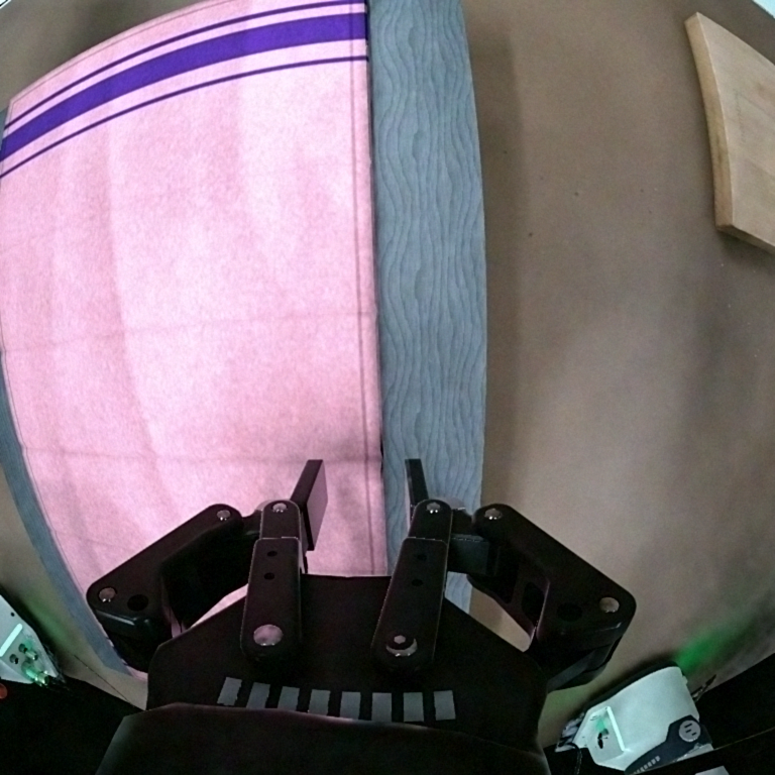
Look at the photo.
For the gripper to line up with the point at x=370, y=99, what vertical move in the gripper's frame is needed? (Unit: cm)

17.1 centimetres up

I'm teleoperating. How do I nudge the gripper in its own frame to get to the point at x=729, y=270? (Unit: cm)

31.5 centimetres right, then 12.1 centimetres up, then 10.7 centimetres forward

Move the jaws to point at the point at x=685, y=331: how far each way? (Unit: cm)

25.9 centimetres right, then 6.2 centimetres up

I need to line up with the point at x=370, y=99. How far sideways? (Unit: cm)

0.2 centimetres right

